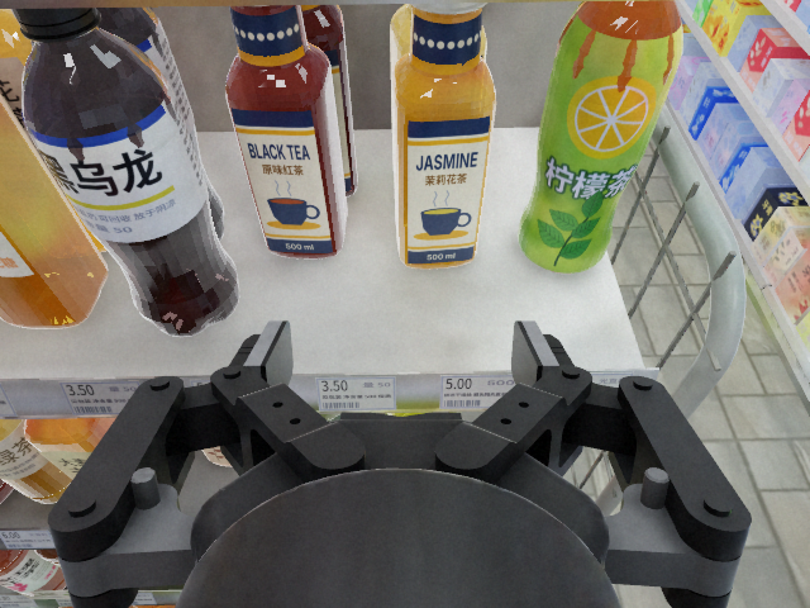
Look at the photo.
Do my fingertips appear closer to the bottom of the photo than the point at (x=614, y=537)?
No.
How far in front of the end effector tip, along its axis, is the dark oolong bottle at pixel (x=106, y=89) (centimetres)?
7.1 cm from the fingertips.
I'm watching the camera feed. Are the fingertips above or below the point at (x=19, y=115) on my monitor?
The fingertips appear below the point at (x=19, y=115) in the picture.
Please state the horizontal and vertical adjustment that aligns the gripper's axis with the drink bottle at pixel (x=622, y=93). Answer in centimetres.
Move the gripper 11.2 cm to the right and 8.3 cm up.
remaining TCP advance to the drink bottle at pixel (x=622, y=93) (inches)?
Close to 4.6 in.
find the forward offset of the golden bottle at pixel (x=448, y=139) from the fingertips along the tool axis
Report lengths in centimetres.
13.8 cm along the approach axis.
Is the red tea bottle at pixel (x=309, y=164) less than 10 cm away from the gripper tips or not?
no
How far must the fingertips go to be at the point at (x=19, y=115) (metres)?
Around 0.278 m to the point at (x=19, y=115).
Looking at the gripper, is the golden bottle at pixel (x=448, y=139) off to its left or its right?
Right, as far as I can tell.
